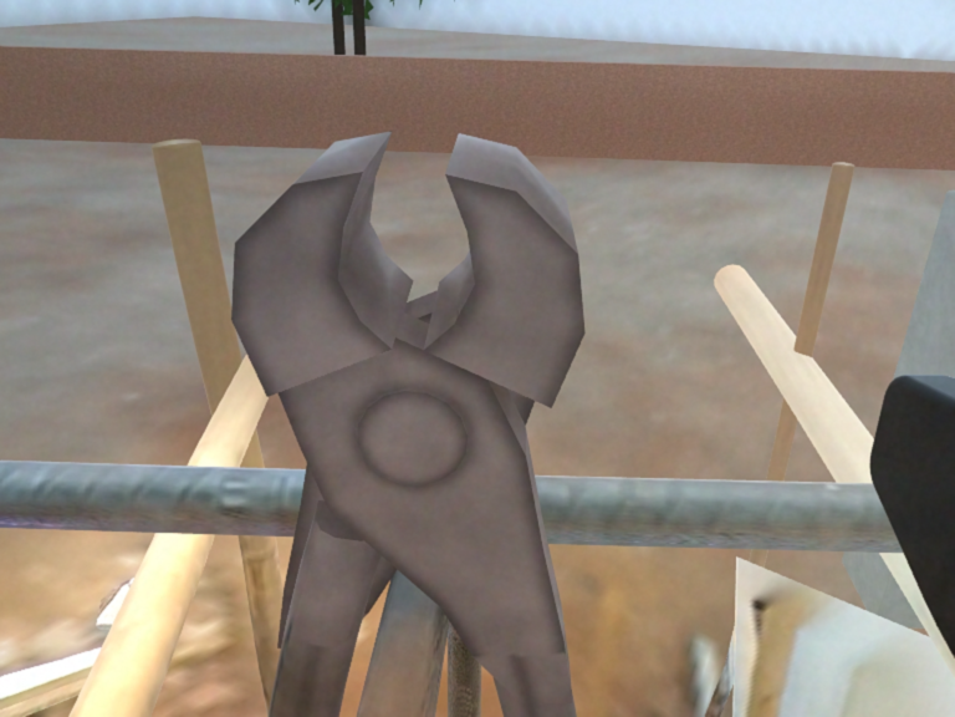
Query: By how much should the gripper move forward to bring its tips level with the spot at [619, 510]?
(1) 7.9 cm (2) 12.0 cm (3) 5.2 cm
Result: 3
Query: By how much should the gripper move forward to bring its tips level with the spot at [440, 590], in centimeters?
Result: 0.6 cm
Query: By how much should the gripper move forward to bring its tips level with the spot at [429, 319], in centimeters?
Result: 1.1 cm
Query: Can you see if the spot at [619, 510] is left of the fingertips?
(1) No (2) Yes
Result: 1
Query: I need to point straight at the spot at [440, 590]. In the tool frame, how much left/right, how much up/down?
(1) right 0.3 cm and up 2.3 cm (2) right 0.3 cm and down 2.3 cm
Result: 2
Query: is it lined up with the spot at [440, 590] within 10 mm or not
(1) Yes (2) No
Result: 2
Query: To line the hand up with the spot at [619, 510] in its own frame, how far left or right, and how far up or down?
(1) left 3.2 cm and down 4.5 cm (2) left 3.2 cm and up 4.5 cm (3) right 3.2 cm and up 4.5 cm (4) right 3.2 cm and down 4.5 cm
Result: 4
